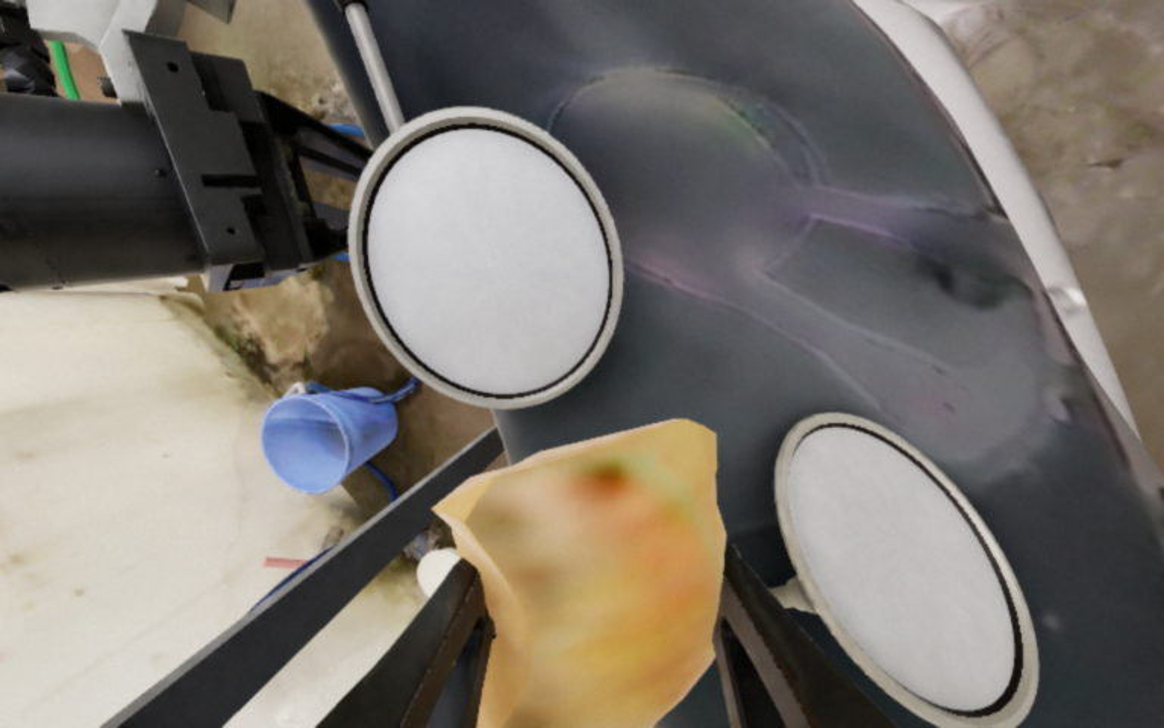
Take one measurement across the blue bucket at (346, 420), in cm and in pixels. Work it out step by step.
True span ≈ 26.5 cm
Opposite edges: (291, 387), (357, 468)
Span in pixels = √((357 - 291)² + (468 - 387)²) = 104 px
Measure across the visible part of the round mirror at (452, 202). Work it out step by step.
True span ≈ 9.1 cm
Opposite edges: (350, 208), (601, 195)
Span in pixels = √((601 - 350)² + (208 - 195)²) = 251 px
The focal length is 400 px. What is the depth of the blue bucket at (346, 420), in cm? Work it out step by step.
Depth = focal length · true span / span in pixels = 400 · 26.5 / 104 = 101.9 cm
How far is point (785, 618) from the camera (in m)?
0.068
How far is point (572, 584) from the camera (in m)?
0.071
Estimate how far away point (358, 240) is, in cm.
14.4
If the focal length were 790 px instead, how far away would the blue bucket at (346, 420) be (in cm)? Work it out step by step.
Depth = focal length · true span / span in pixels = 790 · 26.5 / 104 = 201.3 cm
